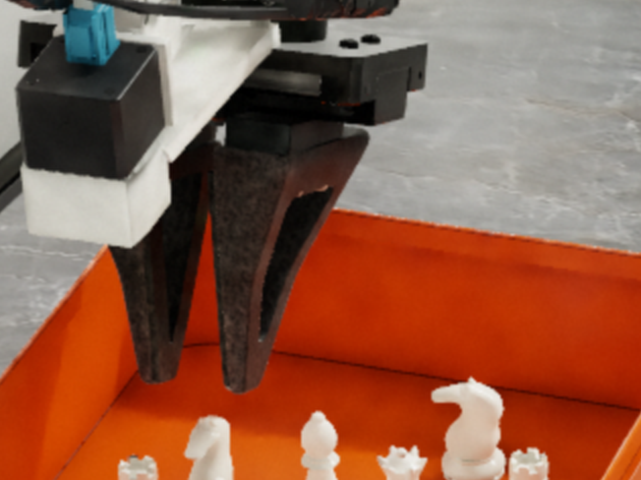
Let me know the depth of pixel column 112, row 80. Answer in meters.
1.39 m.

How far is the white chess knight at column 462, row 438 from me, looking through this camera? Answer in meters.
1.53 m.

depth from camera for pixel column 629, row 11
Answer in meters.
1.79 m.

Determine the distance from pixel column 629, row 11 to the white chess knight at column 462, row 438. Answer in meters.
0.30 m.

What's the distance to pixel column 263, row 407 from the camera position? Answer in meters.
1.58 m.

